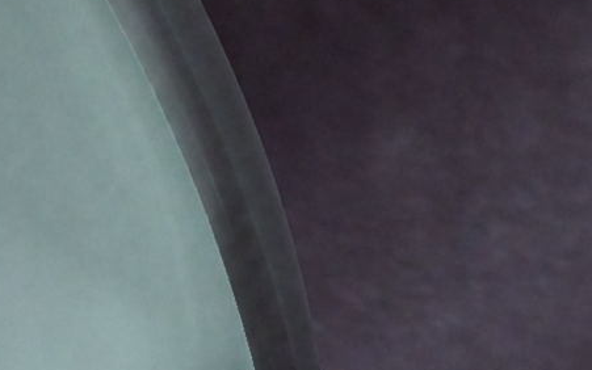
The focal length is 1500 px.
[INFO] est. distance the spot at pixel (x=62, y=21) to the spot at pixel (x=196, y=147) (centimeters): 4
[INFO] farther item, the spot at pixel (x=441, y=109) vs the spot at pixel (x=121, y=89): spot at pixel (x=441, y=109)
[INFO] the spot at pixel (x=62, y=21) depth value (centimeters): 14
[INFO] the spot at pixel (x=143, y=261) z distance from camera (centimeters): 14
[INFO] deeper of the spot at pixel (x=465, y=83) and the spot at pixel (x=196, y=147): spot at pixel (x=465, y=83)
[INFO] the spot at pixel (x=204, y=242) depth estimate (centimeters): 14
